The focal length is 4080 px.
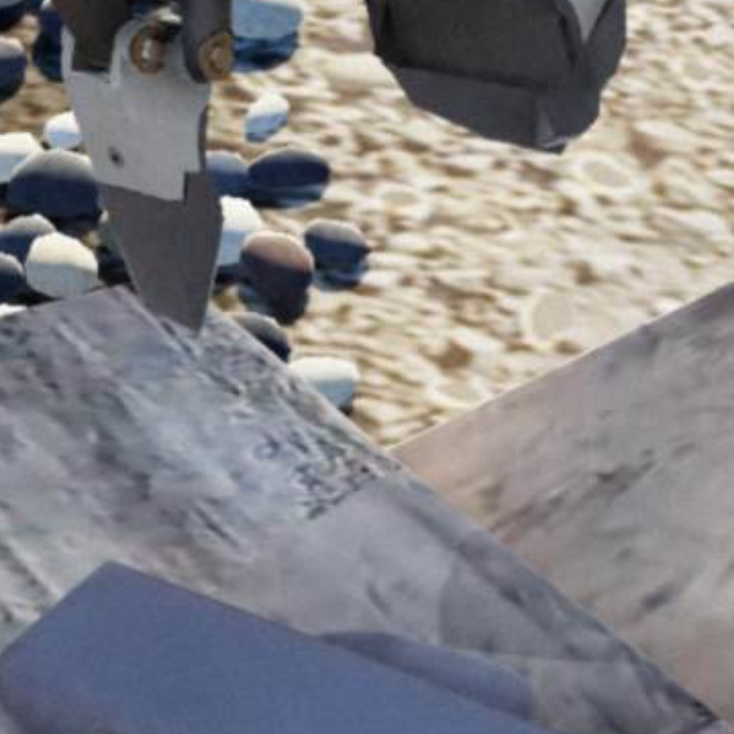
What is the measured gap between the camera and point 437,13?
2.622 feet

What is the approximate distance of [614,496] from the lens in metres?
1.020

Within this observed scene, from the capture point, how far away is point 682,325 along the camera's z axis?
1.077 meters

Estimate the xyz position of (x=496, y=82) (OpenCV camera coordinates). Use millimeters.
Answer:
(25, -55, 793)

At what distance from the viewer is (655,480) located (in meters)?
1.024

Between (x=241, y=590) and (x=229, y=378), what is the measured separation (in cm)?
8.6

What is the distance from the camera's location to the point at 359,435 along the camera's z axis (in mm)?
997

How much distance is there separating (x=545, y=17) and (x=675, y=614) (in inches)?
9.69

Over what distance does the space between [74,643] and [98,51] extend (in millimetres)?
172

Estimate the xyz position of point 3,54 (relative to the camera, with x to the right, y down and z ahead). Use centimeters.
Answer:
(-23.2, -19.9, 260.4)

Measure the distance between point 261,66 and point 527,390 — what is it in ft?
5.136

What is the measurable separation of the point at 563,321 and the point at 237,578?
142.9 cm

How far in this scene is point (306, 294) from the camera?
2404 millimetres

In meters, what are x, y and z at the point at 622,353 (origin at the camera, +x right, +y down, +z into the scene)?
(0.067, -0.003, 1.068)

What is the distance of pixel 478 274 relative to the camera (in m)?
2.411

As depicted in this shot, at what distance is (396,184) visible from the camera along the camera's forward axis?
8.173ft

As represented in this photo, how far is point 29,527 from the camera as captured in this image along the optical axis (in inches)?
38.07

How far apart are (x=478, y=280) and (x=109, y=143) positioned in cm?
166.4
